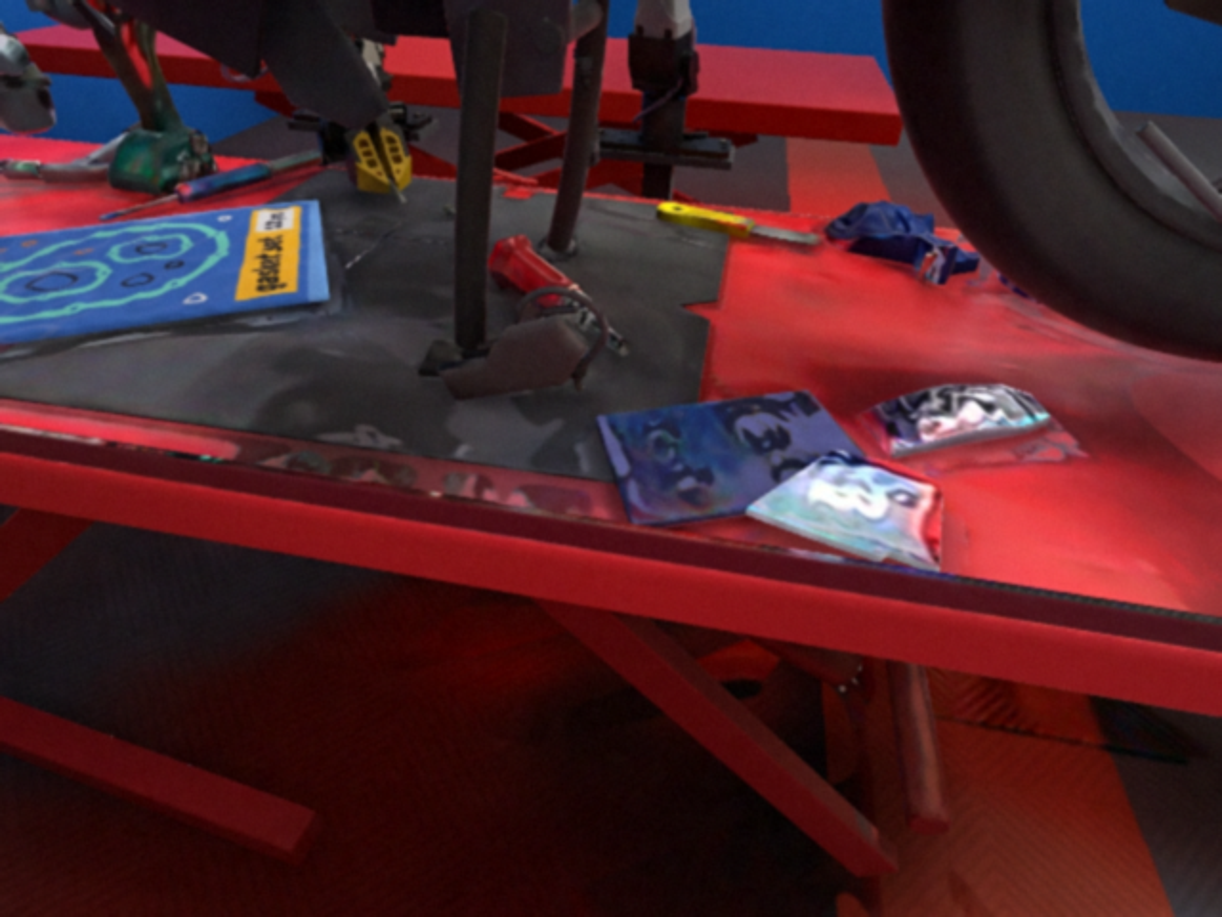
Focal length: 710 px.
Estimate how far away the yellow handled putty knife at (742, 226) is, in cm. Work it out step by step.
Actual span ≈ 18.1 cm
Opposite edges: (656, 209), (817, 242)
Span in the image = √((817 - 656)² + (242 - 209)²) = 164 px
Depth = focal length × actual span / span in the image = 710 × 18.1 / 164 = 78.4 cm
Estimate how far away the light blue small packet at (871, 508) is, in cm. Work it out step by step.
Actual span ≈ 9.4 cm
Opposite edges: (779, 485), (941, 526)
Span in the image = √((941 - 779)² + (526 - 485)²) = 167 px
Depth = focal length × actual span / span in the image = 710 × 9.4 / 167 = 40.0 cm
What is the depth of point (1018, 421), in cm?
50.3
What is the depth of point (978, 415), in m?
0.50
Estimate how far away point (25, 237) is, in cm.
70.2
